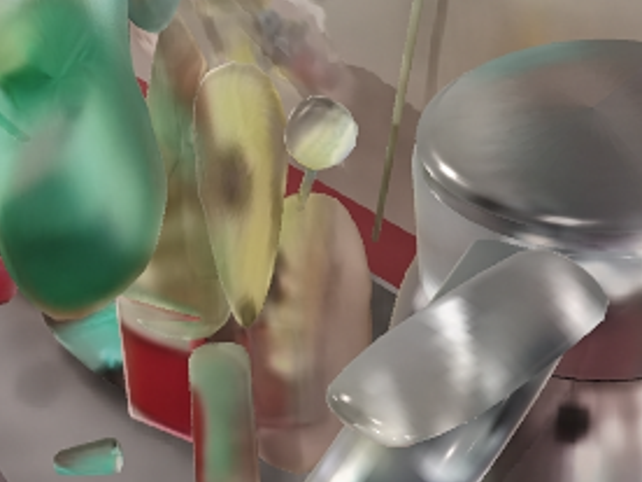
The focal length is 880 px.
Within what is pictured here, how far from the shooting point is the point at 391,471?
0.489 feet

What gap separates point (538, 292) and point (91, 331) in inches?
14.61

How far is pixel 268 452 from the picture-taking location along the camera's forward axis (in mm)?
349

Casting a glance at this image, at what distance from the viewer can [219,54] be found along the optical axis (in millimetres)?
571

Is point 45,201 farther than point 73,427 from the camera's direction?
No

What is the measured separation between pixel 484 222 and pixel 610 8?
17.4 centimetres

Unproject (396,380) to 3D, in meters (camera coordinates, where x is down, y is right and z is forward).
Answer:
(0.020, 0.010, 0.129)

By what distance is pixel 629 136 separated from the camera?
168 mm

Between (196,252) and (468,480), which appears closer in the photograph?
(468,480)

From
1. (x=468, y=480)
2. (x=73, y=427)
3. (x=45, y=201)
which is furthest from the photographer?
(x=73, y=427)

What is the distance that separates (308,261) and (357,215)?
22.3cm

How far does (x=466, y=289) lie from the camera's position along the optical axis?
0.469 ft

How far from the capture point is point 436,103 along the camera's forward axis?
0.188 m

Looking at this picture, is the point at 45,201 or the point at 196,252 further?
the point at 196,252

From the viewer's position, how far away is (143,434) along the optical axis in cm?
44.0

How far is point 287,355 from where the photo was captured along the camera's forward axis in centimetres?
34.3

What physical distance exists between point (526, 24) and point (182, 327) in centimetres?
17.1

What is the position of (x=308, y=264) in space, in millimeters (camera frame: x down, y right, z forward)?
(9, -6, 344)

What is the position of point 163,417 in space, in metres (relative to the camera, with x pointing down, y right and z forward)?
(0.074, -0.065, 0.359)

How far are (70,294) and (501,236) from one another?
15.3cm

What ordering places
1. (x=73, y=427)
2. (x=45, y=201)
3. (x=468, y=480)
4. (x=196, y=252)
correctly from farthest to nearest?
(x=73, y=427) → (x=196, y=252) → (x=45, y=201) → (x=468, y=480)

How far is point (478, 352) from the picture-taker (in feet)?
0.435

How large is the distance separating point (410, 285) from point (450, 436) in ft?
0.223
